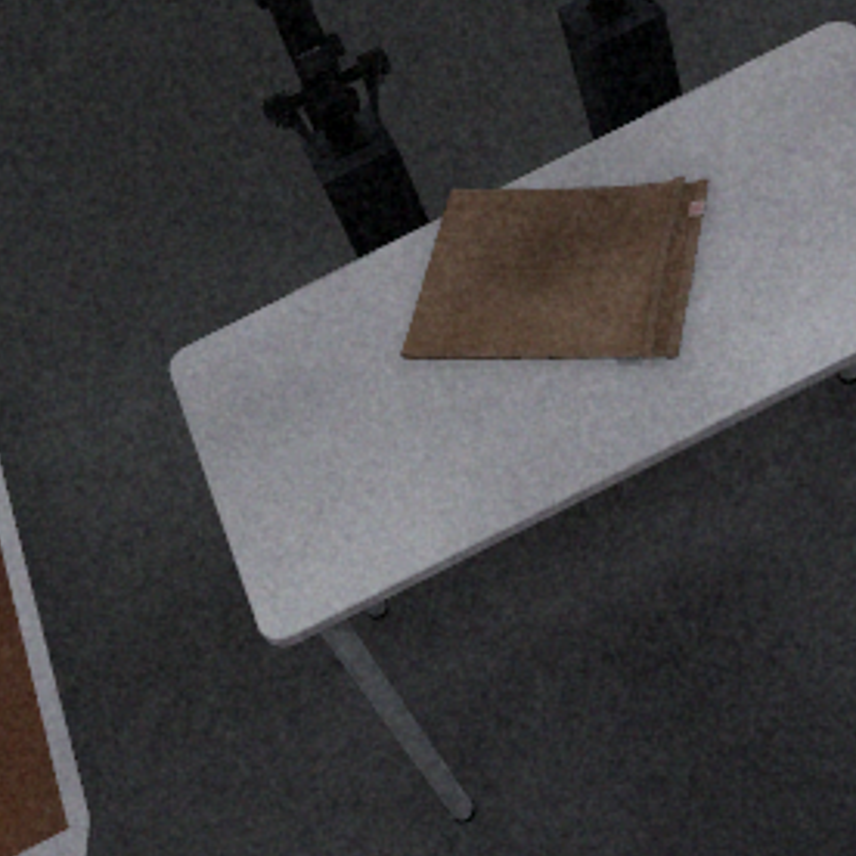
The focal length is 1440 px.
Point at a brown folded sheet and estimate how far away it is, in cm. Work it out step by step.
Position in the image: (609, 274)
Endpoints: (428, 268), (694, 268)
Size in pixels = 694 − 428 = 266 px
Actual size ≈ 40.6 cm
Depth = focal length × actual size ÷ size in pixels = 1440 × 40.6 ÷ 266 = 219.8 cm
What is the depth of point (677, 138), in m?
2.21
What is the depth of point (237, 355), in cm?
222.6
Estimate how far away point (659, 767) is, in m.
2.49
